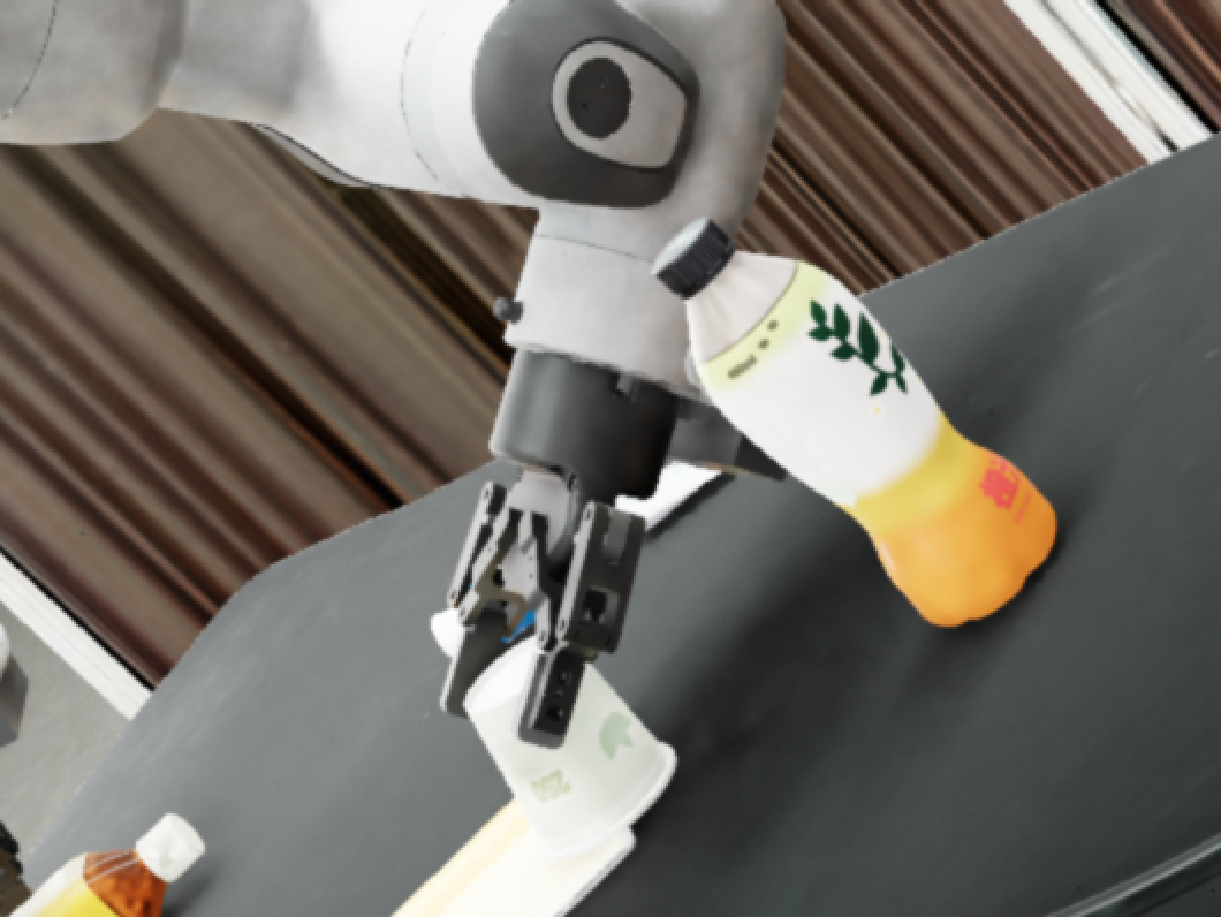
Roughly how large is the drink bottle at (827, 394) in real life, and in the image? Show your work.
Real span ~ 17.1 cm
Opposite edges: (714, 279), (1020, 589)
Span in the image = sqrt((1020 - 714)**2 + (589 - 279)**2) = 436 px
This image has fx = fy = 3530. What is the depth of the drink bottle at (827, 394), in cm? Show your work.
Depth = focal length * real span / span in the image = 3530 * 17.1 / 436 = 138.4 cm
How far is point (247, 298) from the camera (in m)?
2.43
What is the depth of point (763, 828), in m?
1.41
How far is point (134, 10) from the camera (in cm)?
126.7
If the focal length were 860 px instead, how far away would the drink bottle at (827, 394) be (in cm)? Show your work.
Depth = focal length * real span / span in the image = 860 * 17.1 / 436 = 33.7 cm
